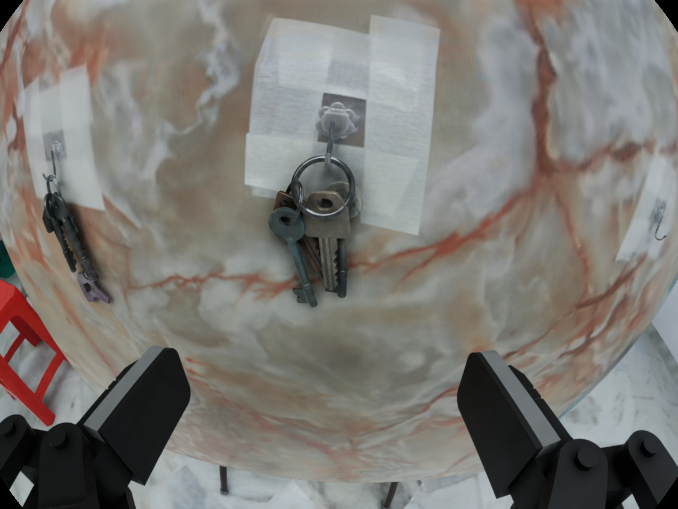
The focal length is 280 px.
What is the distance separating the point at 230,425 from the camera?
32.2cm

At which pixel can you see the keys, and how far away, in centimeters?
(332, 238), 14.6 centimeters

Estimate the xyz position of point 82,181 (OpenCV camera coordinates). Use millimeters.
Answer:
(-191, -54, 141)

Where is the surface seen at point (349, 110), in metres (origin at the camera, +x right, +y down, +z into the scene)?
(0.005, -0.072, 0.126)

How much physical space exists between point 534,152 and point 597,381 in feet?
1.498

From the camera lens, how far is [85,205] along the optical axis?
0.151m

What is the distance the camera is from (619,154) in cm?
12.1

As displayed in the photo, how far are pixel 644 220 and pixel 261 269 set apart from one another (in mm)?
336

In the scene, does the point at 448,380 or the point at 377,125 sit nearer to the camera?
the point at 377,125

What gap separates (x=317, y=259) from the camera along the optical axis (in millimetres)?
163

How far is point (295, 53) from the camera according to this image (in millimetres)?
111

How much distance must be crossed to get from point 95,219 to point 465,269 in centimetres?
27.7

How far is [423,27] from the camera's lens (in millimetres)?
101

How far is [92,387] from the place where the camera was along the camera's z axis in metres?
0.332

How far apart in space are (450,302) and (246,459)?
503 millimetres

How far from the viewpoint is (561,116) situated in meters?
0.116

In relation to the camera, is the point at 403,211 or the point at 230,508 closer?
the point at 403,211

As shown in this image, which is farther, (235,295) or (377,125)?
(235,295)
